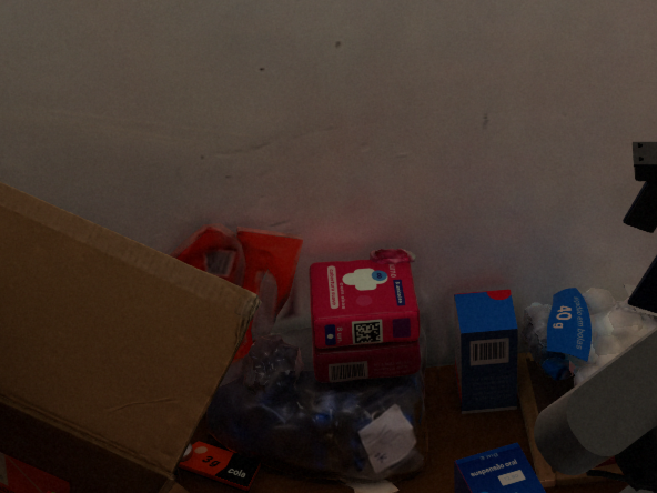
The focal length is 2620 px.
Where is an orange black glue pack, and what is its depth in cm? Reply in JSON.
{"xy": [234, 474], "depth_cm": 229.5}
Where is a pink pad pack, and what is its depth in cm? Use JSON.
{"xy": [362, 304], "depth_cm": 223.8}
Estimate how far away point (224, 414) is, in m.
2.30
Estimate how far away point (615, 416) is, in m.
1.43
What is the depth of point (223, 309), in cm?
194.8
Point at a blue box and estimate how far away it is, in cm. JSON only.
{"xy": [491, 321], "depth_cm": 230.6}
